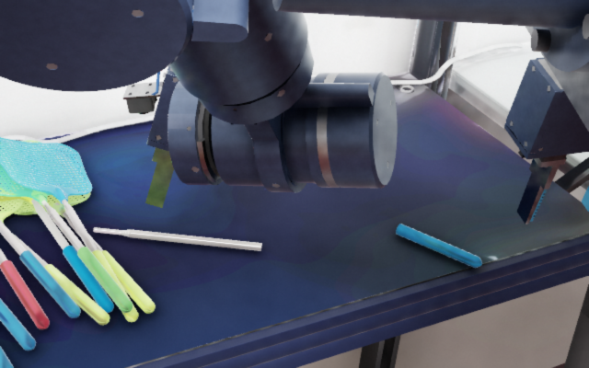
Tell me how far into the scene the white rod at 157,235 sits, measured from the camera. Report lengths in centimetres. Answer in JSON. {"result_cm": 111.3}
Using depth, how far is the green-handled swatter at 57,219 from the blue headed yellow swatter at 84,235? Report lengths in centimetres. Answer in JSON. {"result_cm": 3.3}
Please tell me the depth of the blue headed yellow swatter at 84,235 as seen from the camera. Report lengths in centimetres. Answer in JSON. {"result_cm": 107.9}
